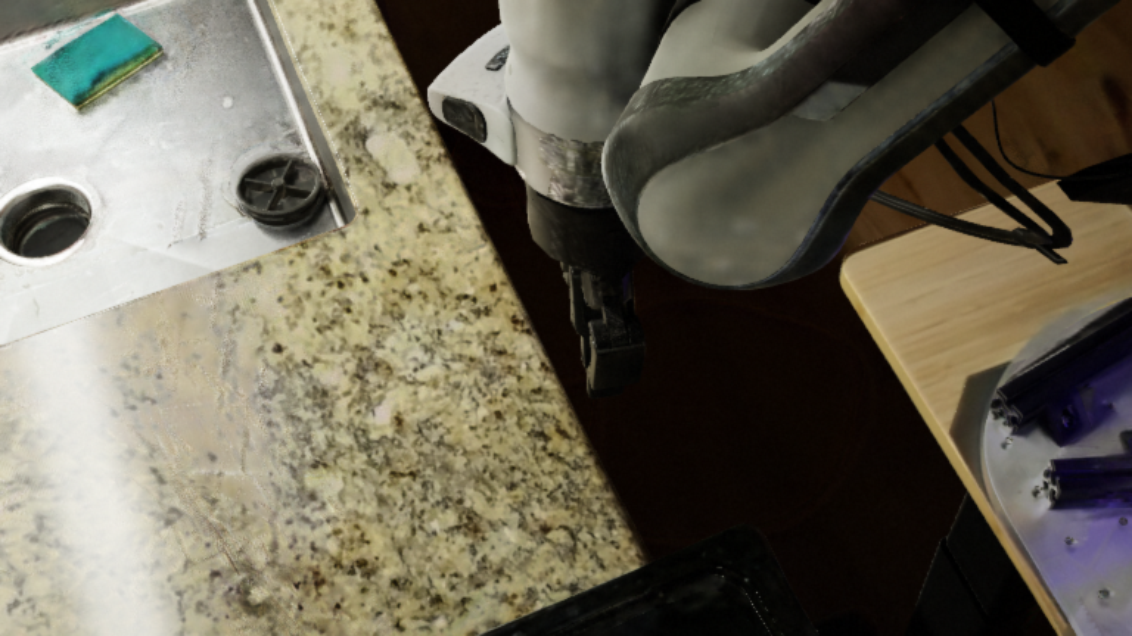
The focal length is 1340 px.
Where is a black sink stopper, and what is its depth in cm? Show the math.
Location: (261, 193)
Edges: (235, 189), (320, 189)
Apparent size = 320 - 235 = 85 px
True size ≈ 8.3 cm
Depth = focal length * true size / apparent size = 1340 * 8.3 / 85 = 130.8 cm
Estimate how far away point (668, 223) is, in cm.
51.1
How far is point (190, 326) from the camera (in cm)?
105.0
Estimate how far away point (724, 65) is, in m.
0.497
